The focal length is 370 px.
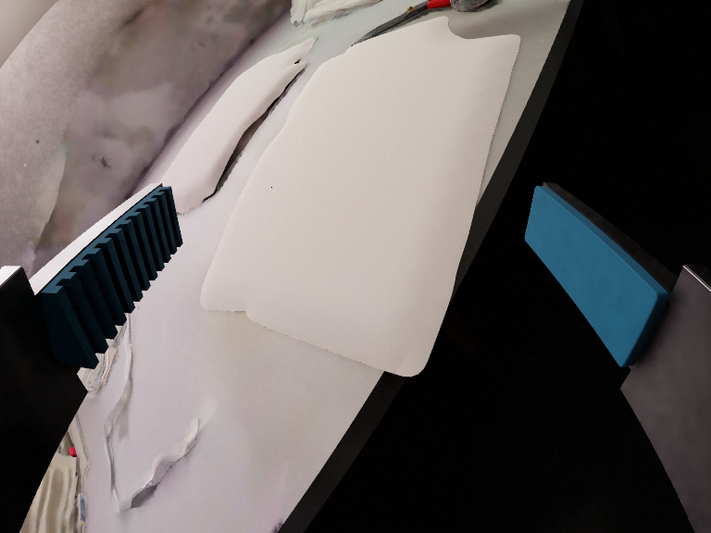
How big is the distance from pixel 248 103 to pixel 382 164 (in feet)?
1.559

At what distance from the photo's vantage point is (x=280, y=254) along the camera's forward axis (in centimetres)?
37.5

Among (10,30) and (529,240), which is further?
(10,30)

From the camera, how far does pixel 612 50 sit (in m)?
1.166

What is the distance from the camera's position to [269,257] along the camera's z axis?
0.384 metres

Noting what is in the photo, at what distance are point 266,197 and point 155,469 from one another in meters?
0.361

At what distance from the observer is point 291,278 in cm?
34.5

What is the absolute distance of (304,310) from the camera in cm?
31.6

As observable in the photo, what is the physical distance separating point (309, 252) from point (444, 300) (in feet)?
0.490

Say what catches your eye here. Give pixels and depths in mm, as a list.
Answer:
- long white strip (157, 470): 333 mm
- red handled scissors (422, 6): 500 mm
- white cloth (198, 162): 668 mm

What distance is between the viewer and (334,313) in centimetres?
29.3

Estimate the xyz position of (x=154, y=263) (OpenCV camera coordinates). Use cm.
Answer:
(-4.5, -0.1, 7.5)

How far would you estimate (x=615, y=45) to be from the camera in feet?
3.724

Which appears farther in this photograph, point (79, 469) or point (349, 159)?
point (79, 469)

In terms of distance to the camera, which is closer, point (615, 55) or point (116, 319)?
point (116, 319)

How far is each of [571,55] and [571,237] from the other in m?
1.565

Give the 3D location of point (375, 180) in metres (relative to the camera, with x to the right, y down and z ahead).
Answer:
(0.019, -0.081, 0.344)

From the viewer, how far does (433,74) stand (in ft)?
1.254
